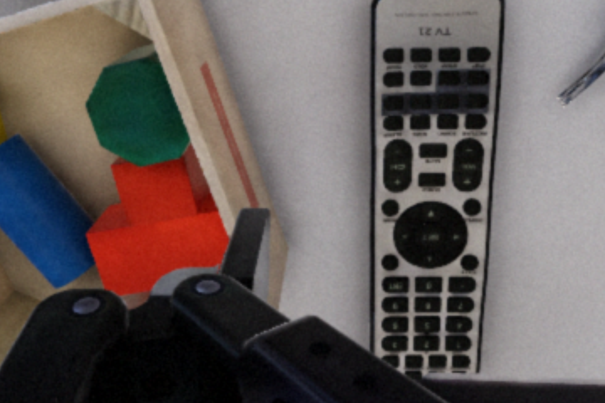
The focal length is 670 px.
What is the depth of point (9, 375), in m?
0.088
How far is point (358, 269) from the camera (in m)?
0.304
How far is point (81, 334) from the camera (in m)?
0.098
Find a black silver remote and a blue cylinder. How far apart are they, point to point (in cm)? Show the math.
Black silver remote: pixel (429, 51), depth ≈ 24.6 cm
Blue cylinder: pixel (36, 209), depth ≈ 26.3 cm
Offset across the image ≈ 16.4 cm
Depth offset = 26.3 - 24.6 = 1.7 cm
Straight-line distance = √(offset across the image² + depth offset²) = √(16.4² + 1.7²) = 16.5 cm
